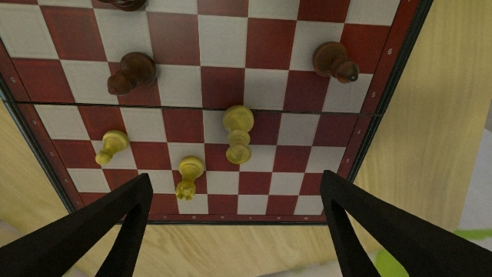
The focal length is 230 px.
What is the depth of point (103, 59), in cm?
17.1
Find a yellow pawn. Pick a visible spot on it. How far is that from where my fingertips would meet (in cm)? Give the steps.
Where the fingertips would meet: pixel (237, 180), depth ~ 11.9 cm
Yellow pawn: pixel (114, 139), depth ~ 19.8 cm
Forward = object depth - fingertip depth = 19.8 - 11.9 = 7.9 cm
Right of the fingertips ~ -11.0 cm
Down from the fingertips ~ -2.1 cm
Total distance = sqrt(forward**2 + right**2 + down**2) = sqrt(7.9**2 + (-11.0)**2 + (-2.1)**2) = 13.7 cm
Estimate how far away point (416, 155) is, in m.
0.268
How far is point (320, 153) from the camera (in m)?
0.227
